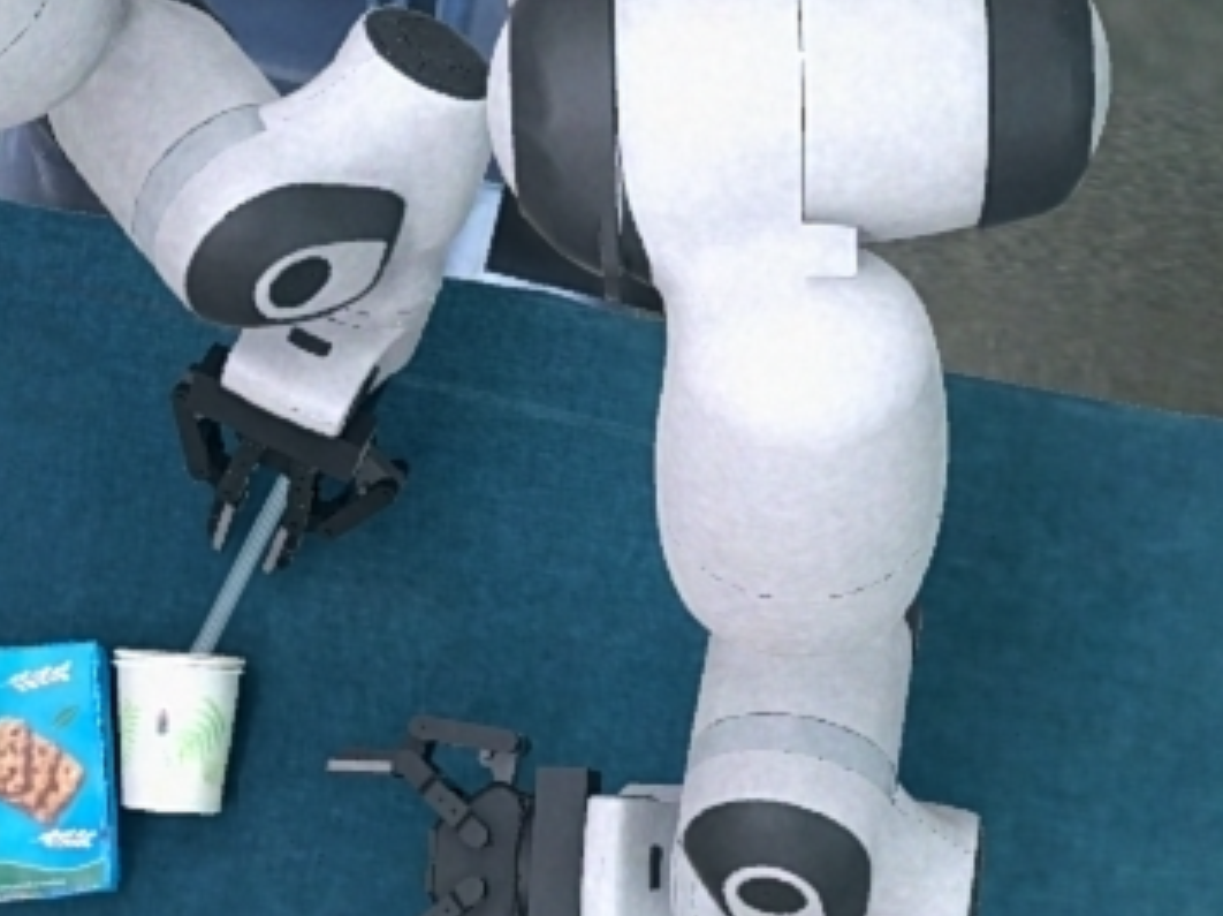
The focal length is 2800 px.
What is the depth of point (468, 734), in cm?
142.4
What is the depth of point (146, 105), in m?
1.269
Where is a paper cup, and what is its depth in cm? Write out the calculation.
Pixel: (164, 769)
Edges: (120, 733), (231, 741)
Apparent size = sqrt((231 - 120)**2 + (741 - 733)**2) = 111 px
True size ~ 5.9 cm
Depth = focal length * true size / apparent size = 2800 * 5.9 / 111 = 148.8 cm
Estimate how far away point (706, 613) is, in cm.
108.4
